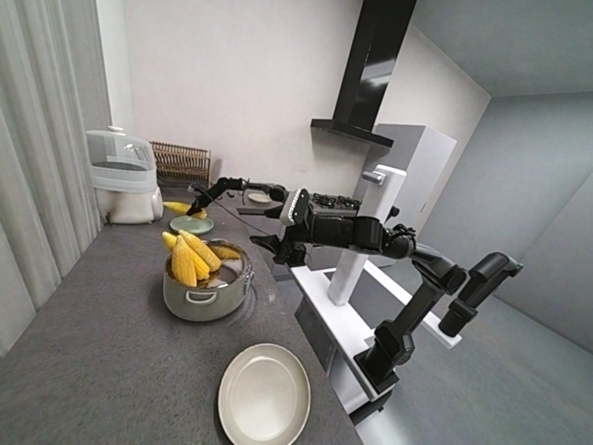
**200 centimetres: is the kitchen appliance seen at (131,171) farther than that from the camera? Write 1 for yes and 0 for no.**
0

**100 centimetres: is the yellow corn seen at (185,262) farther than that from the camera? Write 1 for yes and 0 for no.**
0

**120 centimetres: is the dish rack seen at (172,178) farther than that from the camera? Write 1 for yes and 0 for no.**
1

**80 centimetres: is the cooking pot seen at (231,290) farther than that from the camera? Write 1 for yes and 0 for no.**
0

**100 centimetres: is pixel (259,315) farther than that from the camera? Write 1 for yes and 0 for no.**
0

**80 centimetres: is pixel (288,72) farther than that from the camera? Write 1 for yes and 0 for no.**
1

**is pixel (244,197) more distant from the lens than the white plate seen at (255,382)
Write 1 for yes and 0 for no.**
1

**Relative to the camera, is pixel (211,32) farther off than pixel (331,184)? Write 1 for yes and 0 for no.**
0

